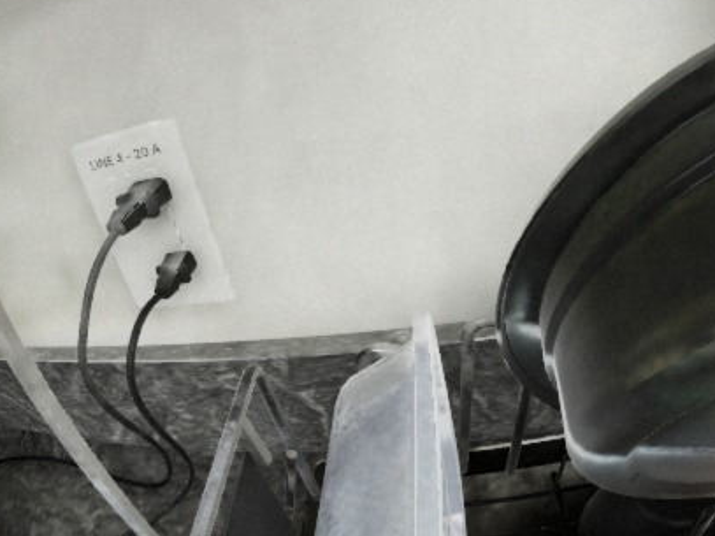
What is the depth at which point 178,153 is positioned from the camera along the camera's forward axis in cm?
21.4

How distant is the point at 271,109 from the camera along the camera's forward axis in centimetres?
20.6

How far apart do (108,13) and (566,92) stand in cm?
23.2

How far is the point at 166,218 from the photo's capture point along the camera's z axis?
0.765 ft

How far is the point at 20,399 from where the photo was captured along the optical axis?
1.094 ft

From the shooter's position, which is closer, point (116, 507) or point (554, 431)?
point (116, 507)

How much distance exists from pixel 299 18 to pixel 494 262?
6.48 inches

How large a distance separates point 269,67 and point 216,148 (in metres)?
0.05

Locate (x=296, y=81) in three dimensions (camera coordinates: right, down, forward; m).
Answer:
(-0.028, -0.088, 0.199)

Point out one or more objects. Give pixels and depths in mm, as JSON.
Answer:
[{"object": "wall plug", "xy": [136, 202], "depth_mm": 201}, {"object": "black dish rack", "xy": [257, 529], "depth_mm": 154}]

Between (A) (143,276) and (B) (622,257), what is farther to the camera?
(A) (143,276)

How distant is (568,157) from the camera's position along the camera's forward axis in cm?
21.2

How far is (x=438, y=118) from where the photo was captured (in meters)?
0.21

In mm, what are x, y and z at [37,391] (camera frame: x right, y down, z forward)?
(-59, 24, 67)

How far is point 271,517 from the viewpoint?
17.1 cm

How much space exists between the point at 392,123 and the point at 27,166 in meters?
0.22

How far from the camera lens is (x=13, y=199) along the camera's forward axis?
23.6cm
